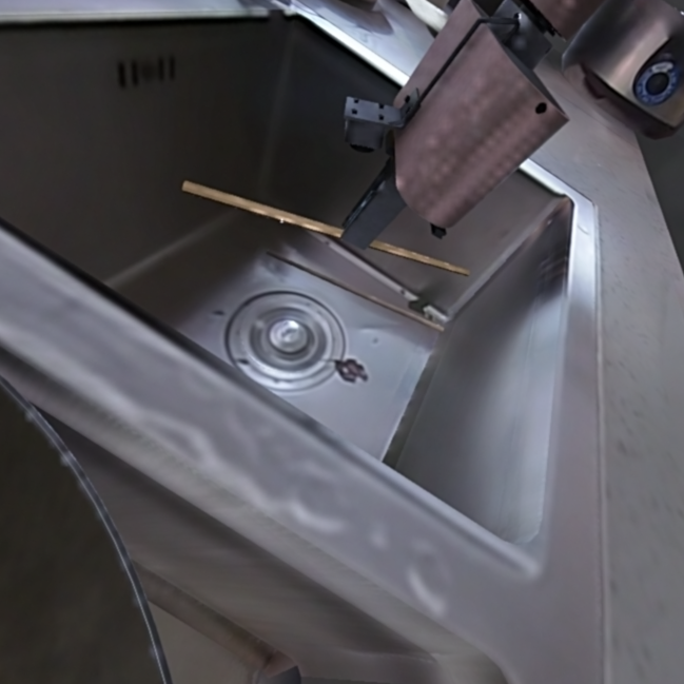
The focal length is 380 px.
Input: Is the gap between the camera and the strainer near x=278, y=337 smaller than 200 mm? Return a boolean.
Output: False
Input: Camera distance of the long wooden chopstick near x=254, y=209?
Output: I'd estimate 285 mm.
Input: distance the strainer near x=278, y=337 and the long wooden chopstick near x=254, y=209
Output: About 133 mm, straight-line.
